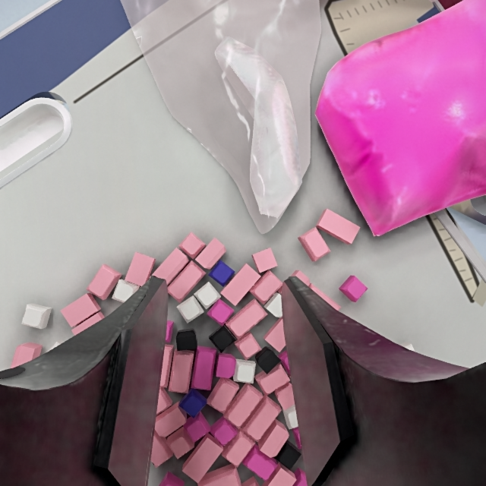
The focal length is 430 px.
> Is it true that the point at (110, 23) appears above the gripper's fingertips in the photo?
Yes
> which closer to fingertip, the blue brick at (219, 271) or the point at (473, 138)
The blue brick at (219, 271)
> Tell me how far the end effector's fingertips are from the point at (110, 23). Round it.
13 cm
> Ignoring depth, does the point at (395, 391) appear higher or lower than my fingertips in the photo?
Lower
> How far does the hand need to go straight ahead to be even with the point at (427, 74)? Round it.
7 cm
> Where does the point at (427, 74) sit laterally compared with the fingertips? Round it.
Right by 8 cm
